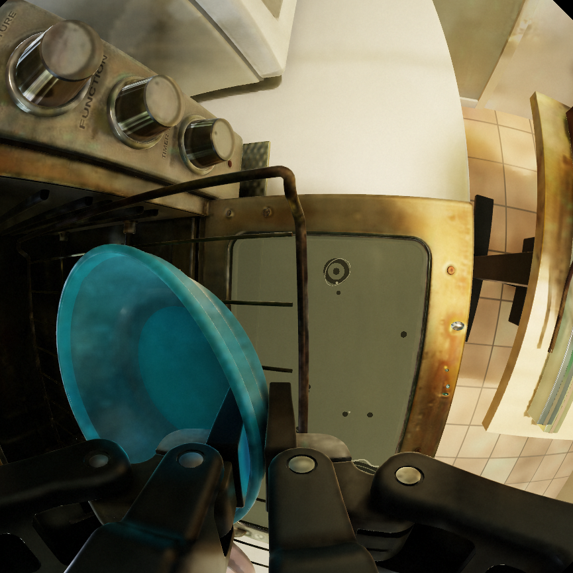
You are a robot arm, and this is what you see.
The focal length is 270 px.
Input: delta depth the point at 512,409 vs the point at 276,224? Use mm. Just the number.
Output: 129
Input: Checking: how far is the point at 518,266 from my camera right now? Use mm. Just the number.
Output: 518
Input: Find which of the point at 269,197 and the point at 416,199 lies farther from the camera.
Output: point at 269,197
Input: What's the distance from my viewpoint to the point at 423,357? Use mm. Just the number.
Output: 158
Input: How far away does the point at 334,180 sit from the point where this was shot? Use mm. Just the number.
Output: 234
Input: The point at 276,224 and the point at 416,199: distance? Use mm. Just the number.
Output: 94
